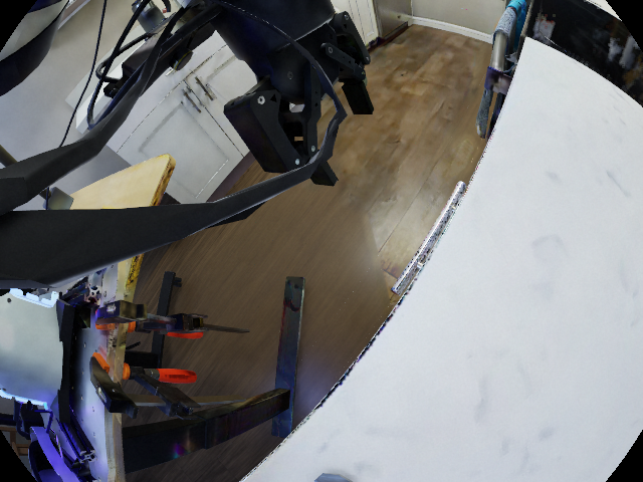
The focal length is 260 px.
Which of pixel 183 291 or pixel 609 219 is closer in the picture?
pixel 609 219

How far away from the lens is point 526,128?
12.1cm

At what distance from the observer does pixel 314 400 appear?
897 millimetres

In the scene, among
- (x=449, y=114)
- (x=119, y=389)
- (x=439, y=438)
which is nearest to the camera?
(x=439, y=438)

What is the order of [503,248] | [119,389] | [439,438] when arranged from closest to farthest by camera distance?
[439,438] < [503,248] < [119,389]

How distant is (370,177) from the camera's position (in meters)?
1.214

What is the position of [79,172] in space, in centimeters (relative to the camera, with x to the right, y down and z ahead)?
(-148.4, -42.3, 103.9)

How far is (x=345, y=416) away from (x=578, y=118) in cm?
25.6

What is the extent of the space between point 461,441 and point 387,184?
46.58 inches

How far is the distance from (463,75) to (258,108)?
1.929 metres

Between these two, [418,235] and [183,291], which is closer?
[418,235]

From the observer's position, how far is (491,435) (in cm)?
7.2

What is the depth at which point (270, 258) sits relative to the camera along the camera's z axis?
119.1 cm

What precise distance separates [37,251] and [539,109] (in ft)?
0.785

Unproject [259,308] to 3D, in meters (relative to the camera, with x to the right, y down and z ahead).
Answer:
(-0.279, 0.306, 1.110)

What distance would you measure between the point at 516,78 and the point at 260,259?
1.179 meters

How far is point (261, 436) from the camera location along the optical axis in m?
0.877

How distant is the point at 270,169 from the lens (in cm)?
16.5

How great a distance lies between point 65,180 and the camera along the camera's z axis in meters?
0.975

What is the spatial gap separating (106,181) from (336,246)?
2.975 ft

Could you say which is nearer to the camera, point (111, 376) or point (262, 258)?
point (111, 376)

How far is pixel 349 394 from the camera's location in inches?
3.87

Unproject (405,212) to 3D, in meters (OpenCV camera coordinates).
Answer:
(0.374, -0.128, 1.098)
